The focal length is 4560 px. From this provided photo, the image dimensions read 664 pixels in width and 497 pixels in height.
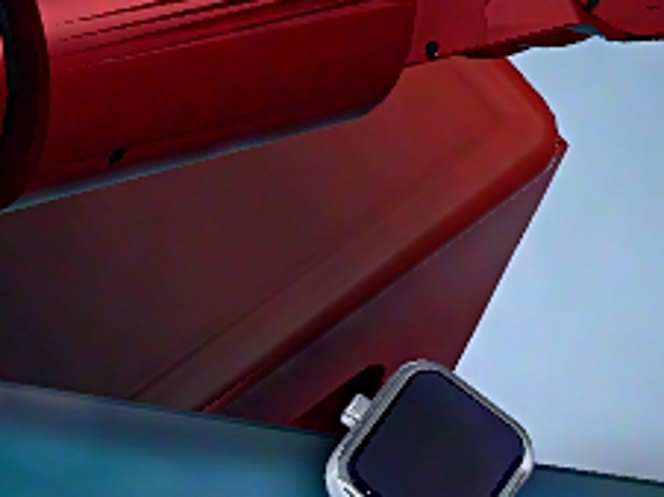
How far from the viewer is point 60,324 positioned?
1531 millimetres

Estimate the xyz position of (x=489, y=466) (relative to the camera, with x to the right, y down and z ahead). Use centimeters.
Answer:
(4.0, 5.6, 116.5)

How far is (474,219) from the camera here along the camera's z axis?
1612 millimetres

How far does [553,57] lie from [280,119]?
1.35m

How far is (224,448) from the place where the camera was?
1158mm

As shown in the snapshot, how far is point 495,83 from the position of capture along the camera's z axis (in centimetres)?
163.2

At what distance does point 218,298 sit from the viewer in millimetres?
1557

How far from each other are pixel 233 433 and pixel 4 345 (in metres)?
0.37

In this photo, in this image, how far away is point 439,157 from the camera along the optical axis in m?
1.61

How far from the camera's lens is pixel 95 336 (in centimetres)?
153.4

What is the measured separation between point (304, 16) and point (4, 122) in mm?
67

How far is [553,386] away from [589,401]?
18mm

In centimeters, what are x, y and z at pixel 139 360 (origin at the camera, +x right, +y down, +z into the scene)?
(-6.5, 3.8, 153.5)

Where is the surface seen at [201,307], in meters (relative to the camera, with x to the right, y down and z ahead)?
(-0.045, 0.020, 1.553)

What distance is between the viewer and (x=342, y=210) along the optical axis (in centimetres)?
159.0

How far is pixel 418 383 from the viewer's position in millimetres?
1169

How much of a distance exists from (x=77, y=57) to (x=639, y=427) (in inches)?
52.39
